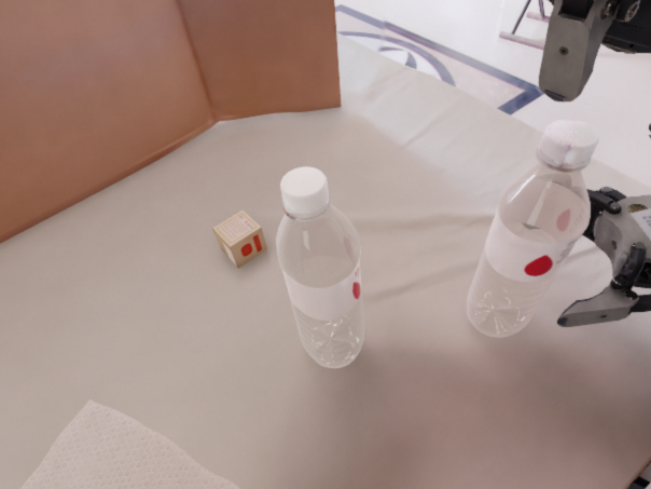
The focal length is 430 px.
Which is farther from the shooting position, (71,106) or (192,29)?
(192,29)

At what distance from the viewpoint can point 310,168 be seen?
0.939ft

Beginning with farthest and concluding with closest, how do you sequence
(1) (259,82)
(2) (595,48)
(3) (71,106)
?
(1) (259,82), (3) (71,106), (2) (595,48)

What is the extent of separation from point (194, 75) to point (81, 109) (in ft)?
0.567

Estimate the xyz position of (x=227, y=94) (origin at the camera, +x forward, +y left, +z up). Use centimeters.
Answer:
(70.2, 16.0, 24.5)

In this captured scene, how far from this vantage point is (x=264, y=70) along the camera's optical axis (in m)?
0.681

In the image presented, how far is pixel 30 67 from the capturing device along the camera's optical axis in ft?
1.674

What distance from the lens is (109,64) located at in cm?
56.7

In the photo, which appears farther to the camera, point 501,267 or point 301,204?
point 501,267

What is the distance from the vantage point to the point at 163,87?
0.636 meters

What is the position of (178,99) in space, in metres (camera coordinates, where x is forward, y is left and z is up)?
(0.663, 0.228, 0.224)

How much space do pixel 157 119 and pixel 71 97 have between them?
0.405 ft

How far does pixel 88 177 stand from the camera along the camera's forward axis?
0.631 m

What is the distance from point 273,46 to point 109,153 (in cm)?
29.3

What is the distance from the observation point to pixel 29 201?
0.593m

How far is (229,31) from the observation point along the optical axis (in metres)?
0.629

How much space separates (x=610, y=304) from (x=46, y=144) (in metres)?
0.656
